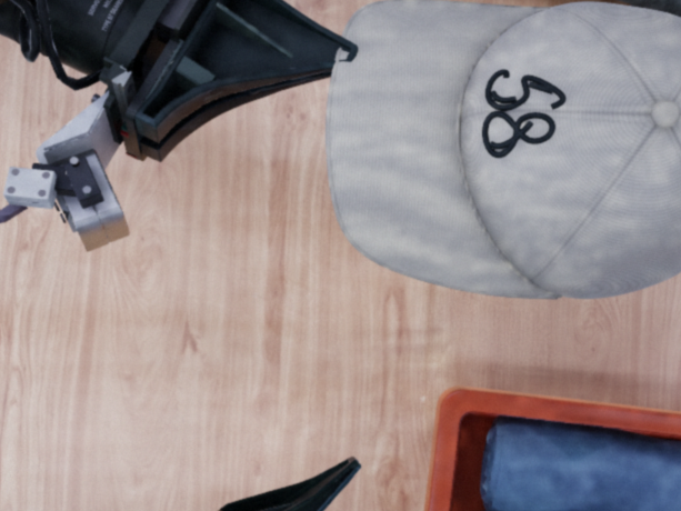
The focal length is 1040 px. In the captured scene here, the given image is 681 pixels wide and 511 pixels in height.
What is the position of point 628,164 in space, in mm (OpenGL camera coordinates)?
(156, 49, -553)

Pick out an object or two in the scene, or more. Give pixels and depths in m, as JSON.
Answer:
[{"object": "beige cap", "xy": [560, 149], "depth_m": 0.548}]

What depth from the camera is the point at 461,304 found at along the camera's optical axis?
2.672ft

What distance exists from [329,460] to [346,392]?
0.053 meters

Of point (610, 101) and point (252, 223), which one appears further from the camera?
point (252, 223)

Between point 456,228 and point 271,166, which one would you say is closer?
point 456,228

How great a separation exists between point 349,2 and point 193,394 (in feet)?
1.090

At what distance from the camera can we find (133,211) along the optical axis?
82.0 centimetres

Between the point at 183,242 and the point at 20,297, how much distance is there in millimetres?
130

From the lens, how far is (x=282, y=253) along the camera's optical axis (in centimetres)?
81.8

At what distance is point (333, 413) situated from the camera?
31.88 inches

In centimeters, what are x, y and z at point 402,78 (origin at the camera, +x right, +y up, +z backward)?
(3.4, 9.8, -57.2)

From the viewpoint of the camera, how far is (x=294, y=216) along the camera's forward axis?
819 mm

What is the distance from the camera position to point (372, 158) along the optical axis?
56.4cm

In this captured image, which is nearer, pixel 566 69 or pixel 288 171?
pixel 566 69

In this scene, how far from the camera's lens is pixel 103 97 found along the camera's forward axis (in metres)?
0.531

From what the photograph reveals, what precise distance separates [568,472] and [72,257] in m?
0.408

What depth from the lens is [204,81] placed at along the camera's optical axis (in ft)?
1.778
